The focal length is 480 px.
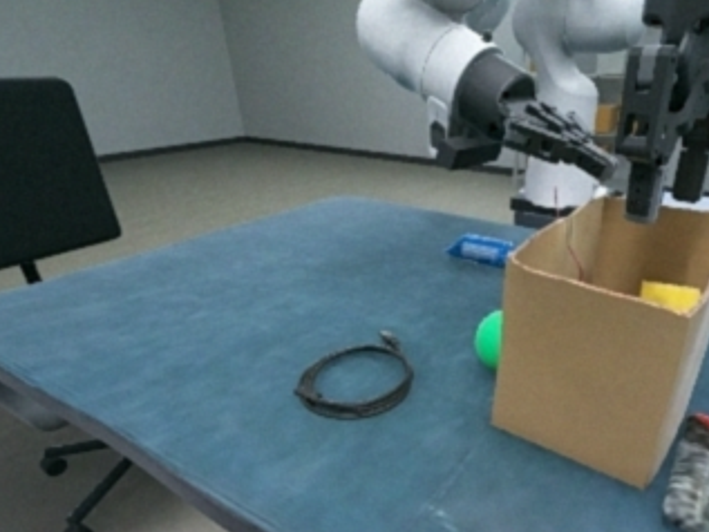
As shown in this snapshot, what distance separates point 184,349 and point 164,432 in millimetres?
140

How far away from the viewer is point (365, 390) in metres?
0.463

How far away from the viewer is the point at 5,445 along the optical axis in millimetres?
1676

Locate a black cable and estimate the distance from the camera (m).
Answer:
(365, 405), 0.424 m

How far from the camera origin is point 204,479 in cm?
38.5

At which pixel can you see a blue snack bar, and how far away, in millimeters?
(486, 247), 703 millimeters

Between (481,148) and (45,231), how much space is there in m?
1.270

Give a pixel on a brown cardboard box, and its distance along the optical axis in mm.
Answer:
(566, 387), 320 mm

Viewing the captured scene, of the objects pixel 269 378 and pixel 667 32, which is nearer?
pixel 667 32

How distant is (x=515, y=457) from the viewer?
351 mm

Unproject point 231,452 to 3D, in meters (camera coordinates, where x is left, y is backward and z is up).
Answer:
(0.092, -0.409, -0.154)

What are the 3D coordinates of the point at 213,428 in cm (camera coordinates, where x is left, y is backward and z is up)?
(11.2, -44.1, -14.3)

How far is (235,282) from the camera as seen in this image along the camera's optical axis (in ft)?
2.428

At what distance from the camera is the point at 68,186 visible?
1480mm

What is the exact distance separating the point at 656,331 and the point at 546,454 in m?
0.148

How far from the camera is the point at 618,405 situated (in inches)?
11.50

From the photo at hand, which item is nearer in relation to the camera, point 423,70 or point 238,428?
point 238,428

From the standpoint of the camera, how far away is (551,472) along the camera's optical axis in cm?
33.0

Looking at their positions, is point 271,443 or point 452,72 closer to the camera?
point 271,443

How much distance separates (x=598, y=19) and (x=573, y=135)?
1.596 feet
